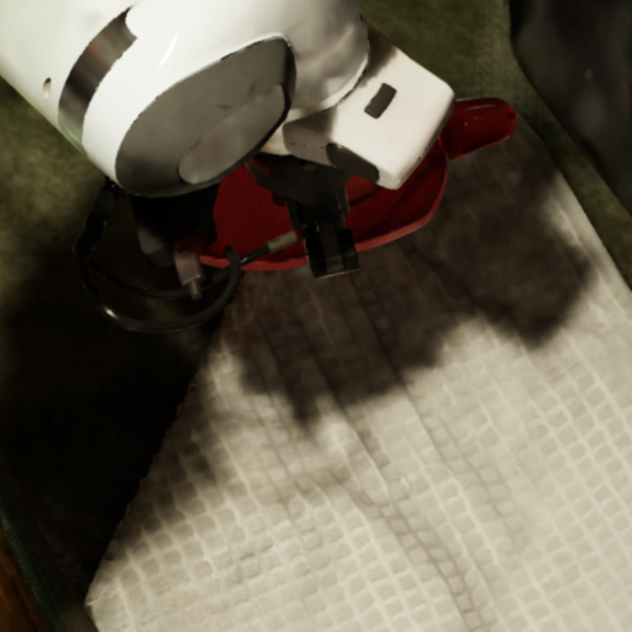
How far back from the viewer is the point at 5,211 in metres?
2.016

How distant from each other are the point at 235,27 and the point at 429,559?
1.431 ft

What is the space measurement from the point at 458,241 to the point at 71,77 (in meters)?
0.453

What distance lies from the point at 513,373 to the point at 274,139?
12.46 inches

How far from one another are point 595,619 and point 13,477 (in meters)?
0.356

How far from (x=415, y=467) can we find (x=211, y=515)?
0.131 m

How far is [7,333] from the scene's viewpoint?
6.509ft

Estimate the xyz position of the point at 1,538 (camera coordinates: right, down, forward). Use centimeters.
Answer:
(-20.2, 14.3, 209.3)

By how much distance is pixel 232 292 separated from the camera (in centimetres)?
170.2

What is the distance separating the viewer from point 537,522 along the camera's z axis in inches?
76.70

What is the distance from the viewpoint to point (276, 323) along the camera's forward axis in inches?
77.73

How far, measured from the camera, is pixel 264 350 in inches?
77.36

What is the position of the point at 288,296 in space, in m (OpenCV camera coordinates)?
(-0.017, -0.012, 1.985)

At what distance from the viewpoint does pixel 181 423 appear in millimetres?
1937

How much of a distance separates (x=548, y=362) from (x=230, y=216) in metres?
0.216

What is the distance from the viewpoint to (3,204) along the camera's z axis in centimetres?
201.8

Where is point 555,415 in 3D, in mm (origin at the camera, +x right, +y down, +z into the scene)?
(144, 60, 1967)

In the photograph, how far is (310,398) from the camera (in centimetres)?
196.5
